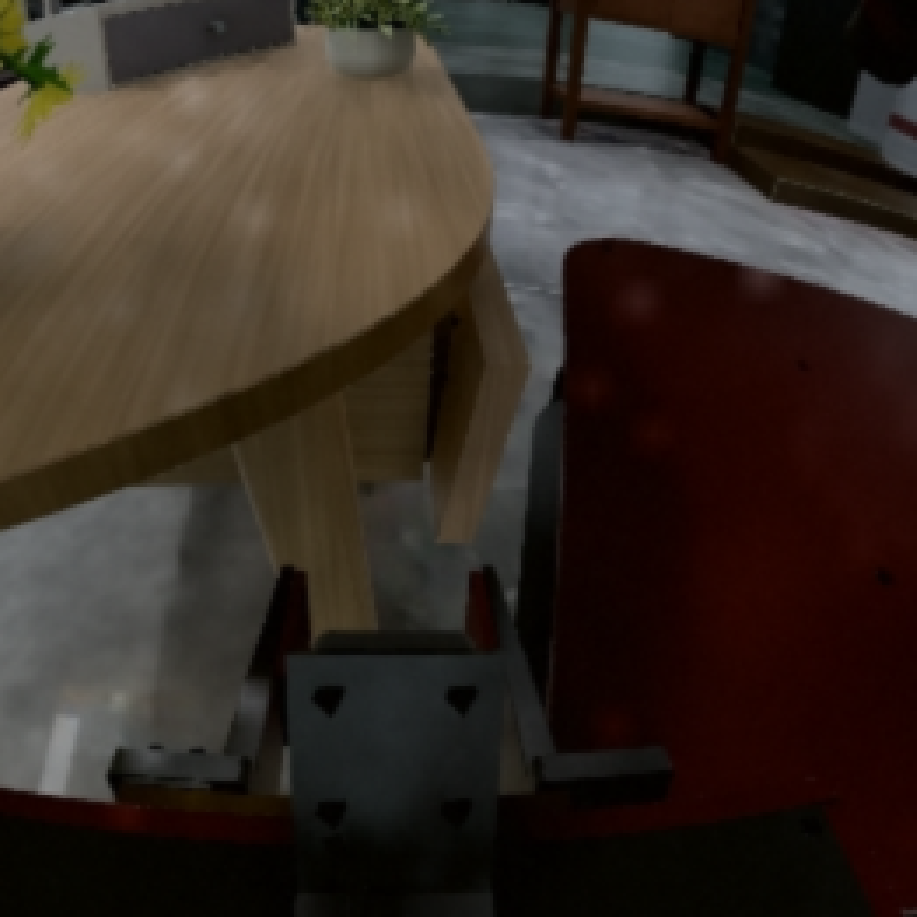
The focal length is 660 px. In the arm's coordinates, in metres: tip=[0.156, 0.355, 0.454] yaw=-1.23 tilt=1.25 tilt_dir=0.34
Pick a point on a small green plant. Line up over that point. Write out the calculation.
Small green plant: pixel (376, 40)
Where the gripper would land: (382, 888)
Offset right in the picture ≈ -0.004 m
Offset up in the picture ≈ 0.406 m
Picture right, in the arm's axes = (cos(yaw), sin(yaw)) = (cos(-1.23), sin(-1.23)) = (0.334, -0.942)
Picture up, in the arm's axes = (-sin(yaw), cos(yaw)) = (0.942, 0.334)
Move = offset right * picture right + offset up * picture up = -0.004 * (0.334, -0.942) + 0.406 * (0.942, 0.334) = (0.381, 0.139) m
New position = tip + move = (0.156, 0.355) + (0.381, 0.139) = (0.537, 0.494) m
Distance to move = sqrt(0.381^2 + 0.139^2) = 0.406 m
Already lined up (within 0.02 m)? 0.406 >= 0.02, so no
